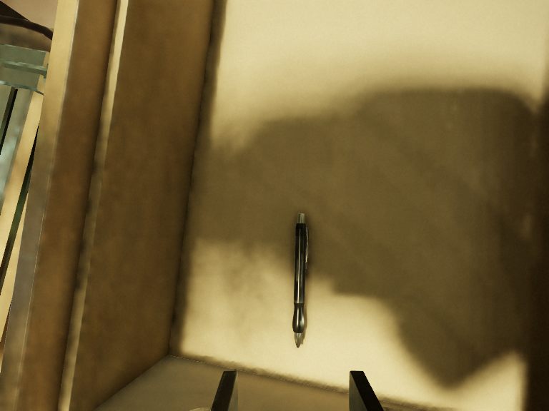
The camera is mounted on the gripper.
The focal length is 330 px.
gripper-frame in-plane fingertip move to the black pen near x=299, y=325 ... right: 0.018 metres and down: 0.037 metres
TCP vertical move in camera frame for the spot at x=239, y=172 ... up
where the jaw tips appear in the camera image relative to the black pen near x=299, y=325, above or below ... below
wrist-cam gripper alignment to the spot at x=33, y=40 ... left: 0.284 metres and up: 0.278 metres
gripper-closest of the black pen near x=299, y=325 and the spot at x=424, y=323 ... the black pen near x=299, y=325
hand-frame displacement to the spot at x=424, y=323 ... right: 0.145 metres, down: 0.031 metres and forward: 0.167 metres
